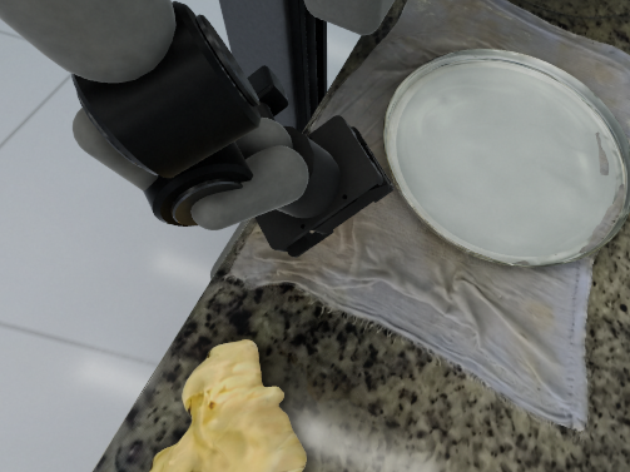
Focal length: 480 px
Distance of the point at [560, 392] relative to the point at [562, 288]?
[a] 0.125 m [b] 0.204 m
[a] 0.125 m

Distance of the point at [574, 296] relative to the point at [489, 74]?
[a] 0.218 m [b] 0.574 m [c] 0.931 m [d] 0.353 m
[d] 0.353 m

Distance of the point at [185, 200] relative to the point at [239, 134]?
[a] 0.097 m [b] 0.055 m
[b] 0.055 m

